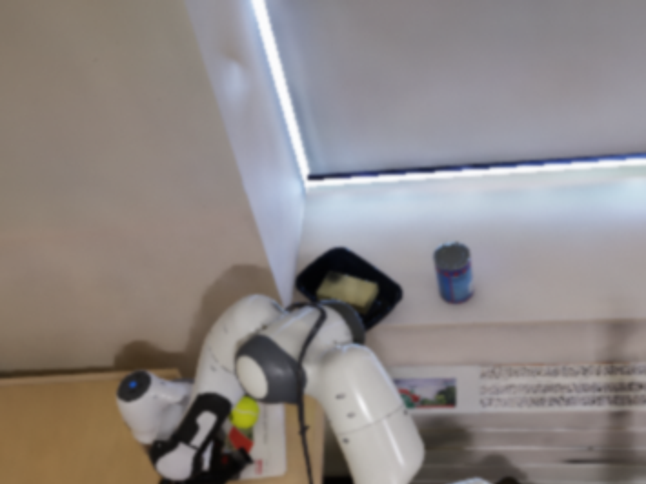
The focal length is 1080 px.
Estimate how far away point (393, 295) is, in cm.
229.4
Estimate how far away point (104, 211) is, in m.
2.157
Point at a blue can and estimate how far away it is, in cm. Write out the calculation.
Position in the image: (454, 268)
Edge pixels: (450, 242), (457, 303)
Span in pixels = sqrt((457 - 450)^2 + (303 - 242)^2) = 61 px
Actual span ≈ 13.1 cm
Depth = focal length * actual span / span in pixels = 1080 * 13.1 / 61 = 231.9 cm
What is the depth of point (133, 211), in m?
2.143
